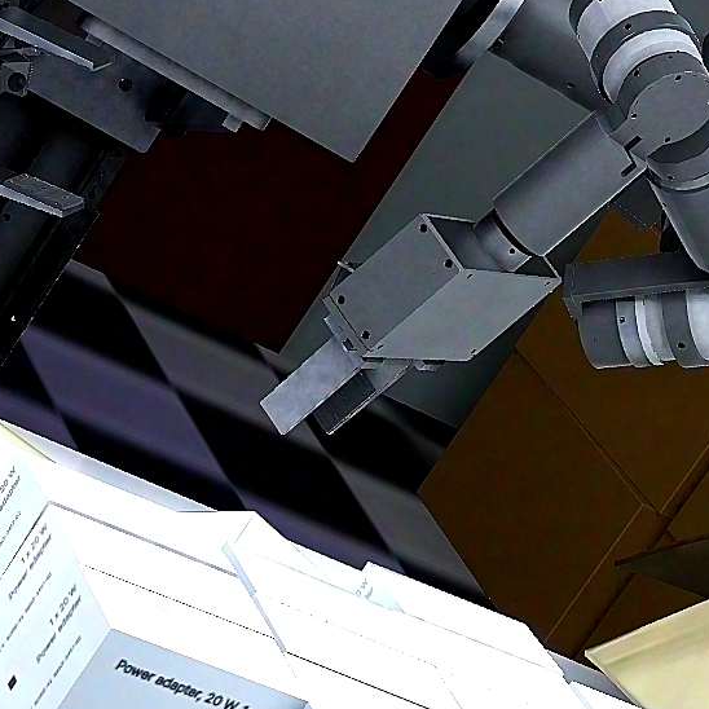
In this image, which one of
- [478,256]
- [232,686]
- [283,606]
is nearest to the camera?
[232,686]

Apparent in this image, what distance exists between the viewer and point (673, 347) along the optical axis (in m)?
2.106

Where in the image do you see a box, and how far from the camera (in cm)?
[255, 577], 132.4 cm

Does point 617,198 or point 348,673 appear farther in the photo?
point 617,198

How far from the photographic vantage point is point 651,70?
1865 mm

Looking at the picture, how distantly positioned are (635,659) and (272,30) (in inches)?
19.83

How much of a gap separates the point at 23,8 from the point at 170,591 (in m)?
1.232

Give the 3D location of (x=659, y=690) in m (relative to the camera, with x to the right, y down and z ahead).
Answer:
(0.205, 0.226, 2.136)

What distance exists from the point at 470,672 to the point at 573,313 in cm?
77.1

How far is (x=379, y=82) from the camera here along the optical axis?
2244mm

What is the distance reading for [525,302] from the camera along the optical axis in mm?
1988

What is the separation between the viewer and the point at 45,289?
103.05 inches

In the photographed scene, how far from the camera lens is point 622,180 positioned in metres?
1.891

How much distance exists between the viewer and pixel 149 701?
1212mm

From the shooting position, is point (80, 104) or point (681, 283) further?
point (80, 104)

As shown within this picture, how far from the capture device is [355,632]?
1337mm

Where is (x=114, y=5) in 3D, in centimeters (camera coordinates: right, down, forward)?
(-16.6, -24.1, 219.0)

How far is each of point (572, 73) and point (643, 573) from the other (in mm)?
436
